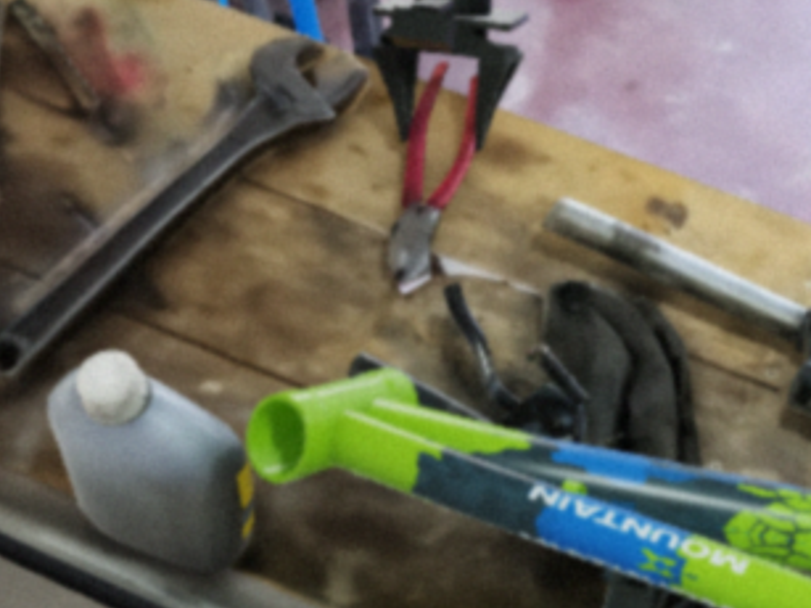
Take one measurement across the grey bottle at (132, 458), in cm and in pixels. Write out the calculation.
Actual size ≈ 15.8 cm
Endpoints: (47, 407), (250, 529)
Size in the image = √((250 - 47)² + (529 - 407)²) = 237 px
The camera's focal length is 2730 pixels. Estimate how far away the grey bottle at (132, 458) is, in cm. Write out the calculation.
Distance from the camera = focal length × actual size / size in the image = 2730 × 15.8 / 237 = 182.0 cm
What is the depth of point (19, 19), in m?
2.129
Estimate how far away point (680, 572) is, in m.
1.575
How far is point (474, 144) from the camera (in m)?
2.012
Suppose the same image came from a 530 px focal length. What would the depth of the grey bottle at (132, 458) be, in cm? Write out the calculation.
Distance from the camera = focal length × actual size / size in the image = 530 × 15.8 / 237 = 35.3 cm
